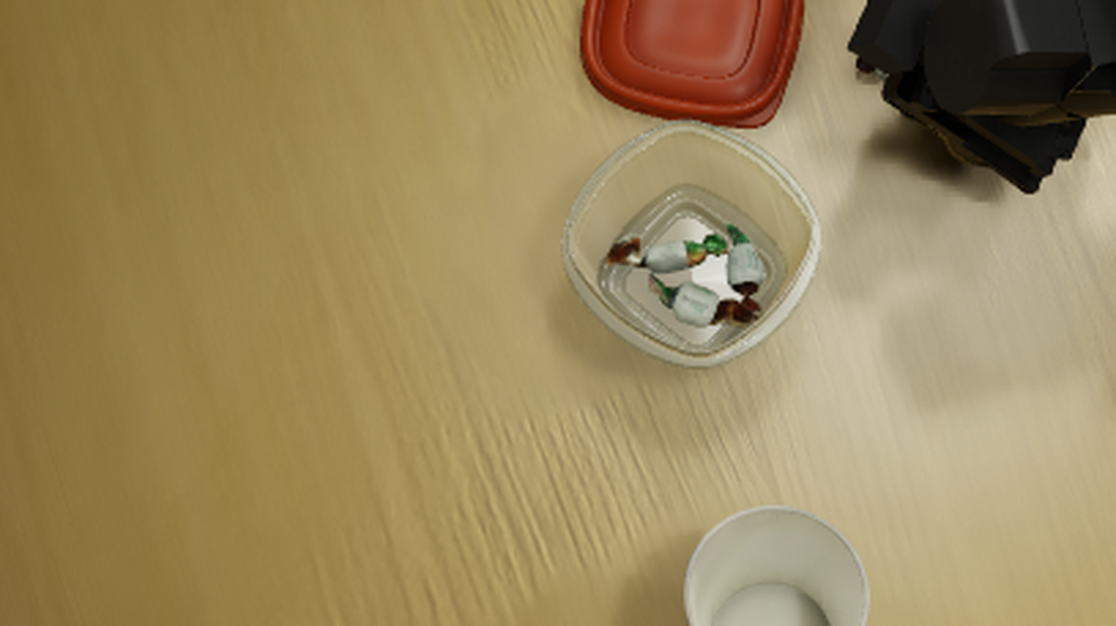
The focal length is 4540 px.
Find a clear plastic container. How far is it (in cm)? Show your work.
Pixel: (753, 189)
Endpoints: (606, 158), (777, 330)
Apparent size = sqrt((777 - 606)**2 + (330 - 158)**2) = 243 px
Physical size ~ 12.3 cm
Depth = focal length * physical size / apparent size = 4540 * 12.3 / 243 = 229.8 cm
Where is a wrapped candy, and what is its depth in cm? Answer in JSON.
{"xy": [748, 263], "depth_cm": 233.0}
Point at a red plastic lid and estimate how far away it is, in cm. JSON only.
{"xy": [718, 23], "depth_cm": 238.8}
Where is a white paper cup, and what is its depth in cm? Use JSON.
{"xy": [808, 594], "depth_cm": 229.3}
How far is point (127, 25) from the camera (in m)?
2.392
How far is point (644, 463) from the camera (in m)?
2.323
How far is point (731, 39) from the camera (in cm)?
238.4
